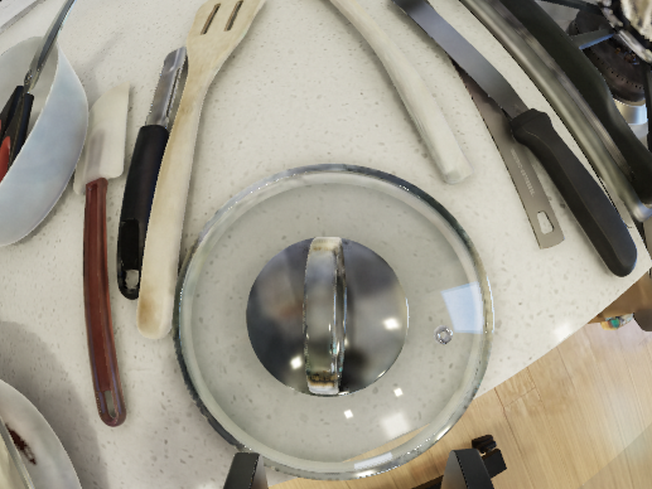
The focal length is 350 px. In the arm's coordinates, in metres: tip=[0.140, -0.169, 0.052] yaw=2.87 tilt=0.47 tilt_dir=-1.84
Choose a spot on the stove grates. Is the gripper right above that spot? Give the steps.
Stove grates: pixel (571, 61)
Where the gripper would land: (353, 416)
Error right in the image ≈ 0.161 m
Error up in the image ≈ 0.216 m
Image right, in the arm's axes = (cos(yaw), sin(yaw)) = (cos(2.87), sin(2.87)) = (-0.963, 0.268)
Image up, in the arm's axes = (-sin(yaw), cos(yaw)) = (-0.268, -0.963)
Move = error right × image right + error up × image up = 0.161 × (-0.963, 0.268) + 0.216 × (-0.268, -0.963) = (-0.213, -0.165) m
New position = tip + move = (0.140, -0.169) + (-0.213, -0.165) = (-0.073, -0.334) m
Distance to move = √((-0.213)² + (-0.165)²) = 0.269 m
Lined up (within 0.02 m)? 0.269 ≥ 0.02, so no
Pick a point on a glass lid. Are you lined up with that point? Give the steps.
Glass lid: pixel (334, 372)
Where the gripper would land: (353, 416)
Error right in the image ≈ -0.008 m
Error up in the image ≈ 0.025 m
Image right, in the arm's axes = (cos(yaw), sin(yaw)) = (cos(2.87), sin(2.87)) = (-0.963, 0.268)
Image up, in the arm's axes = (-sin(yaw), cos(yaw)) = (-0.268, -0.963)
Move = error right × image right + error up × image up = -0.008 × (-0.963, 0.268) + 0.025 × (-0.268, -0.963) = (0.001, -0.026) m
New position = tip + move = (0.140, -0.169) + (0.001, -0.026) = (0.141, -0.195) m
Distance to move = √(0.001² + (-0.026)²) = 0.026 m
Lined up (within 0.02 m)? 0.026 ≥ 0.02, so no
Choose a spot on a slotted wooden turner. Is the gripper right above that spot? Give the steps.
Slotted wooden turner: pixel (179, 151)
Where the gripper would land: (353, 416)
Error right in the image ≈ -0.105 m
Error up in the image ≈ 0.142 m
Image right, in the arm's axes = (cos(yaw), sin(yaw)) = (cos(2.87), sin(2.87)) = (-0.963, 0.268)
Image up, in the arm's axes = (-sin(yaw), cos(yaw)) = (-0.268, -0.963)
Move = error right × image right + error up × image up = -0.105 × (-0.963, 0.268) + 0.142 × (-0.268, -0.963) = (0.063, -0.165) m
New position = tip + move = (0.140, -0.169) + (0.063, -0.165) = (0.203, -0.334) m
Distance to move = √(0.063² + (-0.165)²) = 0.177 m
Lined up (within 0.02 m)? 0.177 ≥ 0.02, so no
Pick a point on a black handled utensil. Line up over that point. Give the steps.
Black handled utensil: pixel (580, 198)
Where the gripper would land: (353, 416)
Error right in the image ≈ 0.146 m
Error up in the image ≈ 0.114 m
Image right, in the arm's axes = (cos(yaw), sin(yaw)) = (cos(2.87), sin(2.87)) = (-0.963, 0.268)
Image up, in the arm's axes = (-sin(yaw), cos(yaw)) = (-0.268, -0.963)
Move = error right × image right + error up × image up = 0.146 × (-0.963, 0.268) + 0.114 × (-0.268, -0.963) = (-0.171, -0.071) m
New position = tip + move = (0.140, -0.169) + (-0.171, -0.071) = (-0.031, -0.240) m
Distance to move = √((-0.171)² + (-0.071)²) = 0.185 m
Lined up already (within 0.02 m)? 0.185 ≥ 0.02, so no
